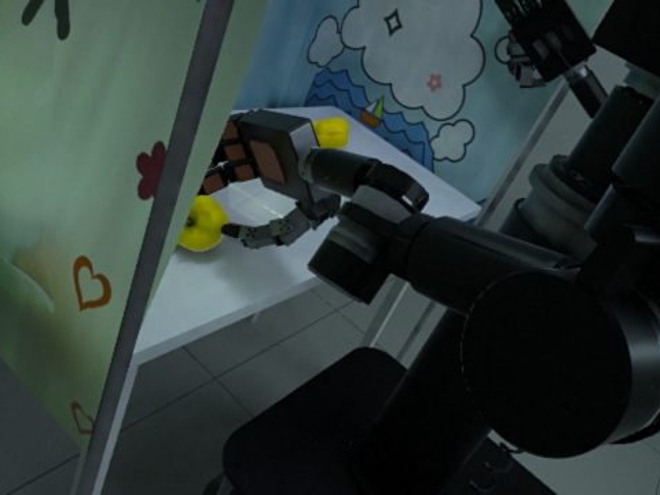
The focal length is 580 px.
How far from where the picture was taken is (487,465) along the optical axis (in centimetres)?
98.5

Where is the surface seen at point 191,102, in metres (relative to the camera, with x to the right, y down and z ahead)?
(-0.100, -0.105, 0.423)

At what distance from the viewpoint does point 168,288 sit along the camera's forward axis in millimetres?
746

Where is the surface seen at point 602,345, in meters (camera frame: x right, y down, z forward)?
(0.130, 0.047, 0.275)

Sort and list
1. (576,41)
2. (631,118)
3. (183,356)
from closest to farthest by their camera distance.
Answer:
(631,118) → (576,41) → (183,356)

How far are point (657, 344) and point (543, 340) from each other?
55 millimetres

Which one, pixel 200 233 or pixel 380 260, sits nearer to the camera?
pixel 380 260

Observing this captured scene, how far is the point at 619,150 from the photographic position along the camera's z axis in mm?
701

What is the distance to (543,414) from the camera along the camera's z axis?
29.7 centimetres

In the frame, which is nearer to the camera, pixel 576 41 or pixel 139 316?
pixel 139 316

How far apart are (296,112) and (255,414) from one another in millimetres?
812

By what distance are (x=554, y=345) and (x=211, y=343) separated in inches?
60.89

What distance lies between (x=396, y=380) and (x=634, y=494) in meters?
1.173

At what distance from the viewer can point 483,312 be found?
0.327m

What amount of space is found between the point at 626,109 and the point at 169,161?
54.4 cm

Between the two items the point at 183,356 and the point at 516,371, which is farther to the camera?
the point at 183,356

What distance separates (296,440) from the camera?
106.6cm

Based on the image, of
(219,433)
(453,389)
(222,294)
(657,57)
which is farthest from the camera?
(219,433)

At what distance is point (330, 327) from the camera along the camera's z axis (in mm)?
2020

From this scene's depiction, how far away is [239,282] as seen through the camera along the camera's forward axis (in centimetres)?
81.0

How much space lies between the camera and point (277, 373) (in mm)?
1749

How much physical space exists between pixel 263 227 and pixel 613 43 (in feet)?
1.520

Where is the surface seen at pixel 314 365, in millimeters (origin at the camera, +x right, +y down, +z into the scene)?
(-50, 370, 1839)
